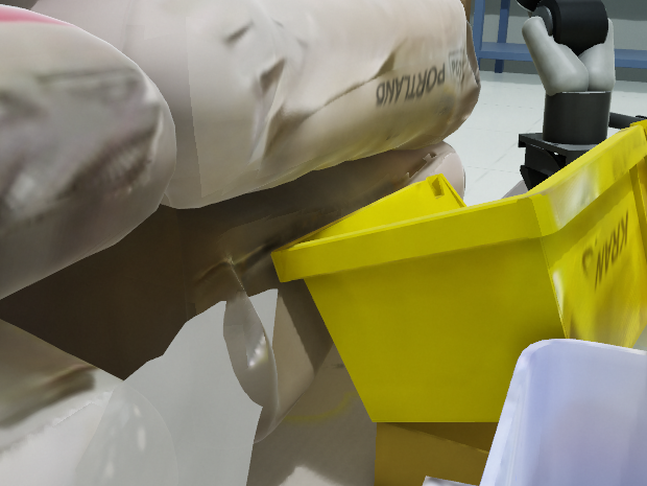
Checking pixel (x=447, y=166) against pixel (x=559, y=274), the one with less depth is pixel (x=559, y=274).
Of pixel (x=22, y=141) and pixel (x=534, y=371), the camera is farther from pixel (x=534, y=371).
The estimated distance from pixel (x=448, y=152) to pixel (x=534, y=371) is 33 centimetres.
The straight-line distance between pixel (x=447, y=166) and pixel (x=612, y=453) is 32 centimetres.
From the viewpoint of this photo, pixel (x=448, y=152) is 63 centimetres away.
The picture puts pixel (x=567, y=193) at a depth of 33 centimetres.
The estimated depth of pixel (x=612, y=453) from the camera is 34 centimetres.
